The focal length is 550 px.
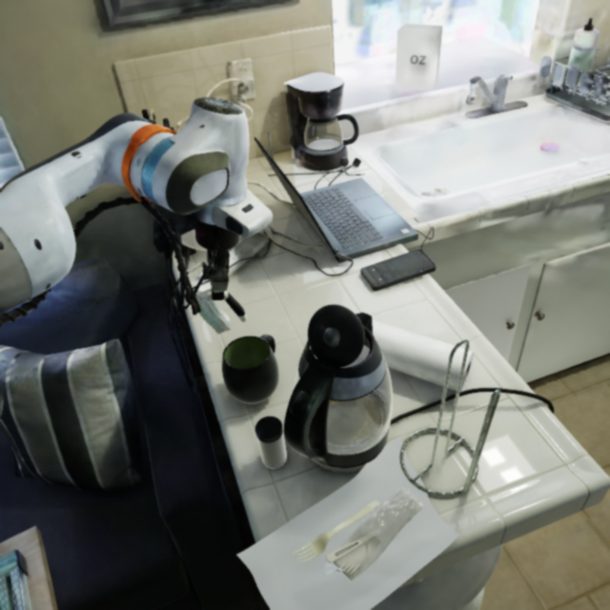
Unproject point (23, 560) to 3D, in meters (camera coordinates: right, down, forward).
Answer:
(-0.531, 0.482, 1.037)

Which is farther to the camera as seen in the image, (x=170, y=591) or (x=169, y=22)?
(x=169, y=22)

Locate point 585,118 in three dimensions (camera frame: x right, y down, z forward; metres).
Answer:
(0.969, -0.643, 1.900)

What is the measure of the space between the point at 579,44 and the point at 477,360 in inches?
54.69

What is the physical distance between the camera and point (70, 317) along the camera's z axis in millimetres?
1593

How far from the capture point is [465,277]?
1654mm

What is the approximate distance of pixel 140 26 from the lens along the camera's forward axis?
1485 mm

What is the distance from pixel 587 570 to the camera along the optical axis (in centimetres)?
166.3

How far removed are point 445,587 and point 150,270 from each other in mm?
1387

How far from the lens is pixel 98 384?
1343mm

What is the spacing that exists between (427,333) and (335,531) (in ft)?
1.572

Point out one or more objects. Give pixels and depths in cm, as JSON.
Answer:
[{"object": "laptop", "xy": [343, 219], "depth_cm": 146.3}, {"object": "cream plastic fork", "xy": [320, 545], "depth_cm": 82.8}, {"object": "black coffee maker", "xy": [304, 96], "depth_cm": 158.9}, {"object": "glass electric kettle", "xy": [347, 407], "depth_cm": 81.0}, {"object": "striped cushion", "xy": [82, 412], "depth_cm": 135.8}]

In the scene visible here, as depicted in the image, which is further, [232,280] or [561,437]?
[232,280]

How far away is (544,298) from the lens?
1.839 meters

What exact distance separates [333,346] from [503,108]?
1.539 m

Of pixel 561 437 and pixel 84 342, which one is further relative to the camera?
pixel 84 342

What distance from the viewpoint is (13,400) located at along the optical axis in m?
1.355

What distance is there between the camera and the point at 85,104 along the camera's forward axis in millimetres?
1558
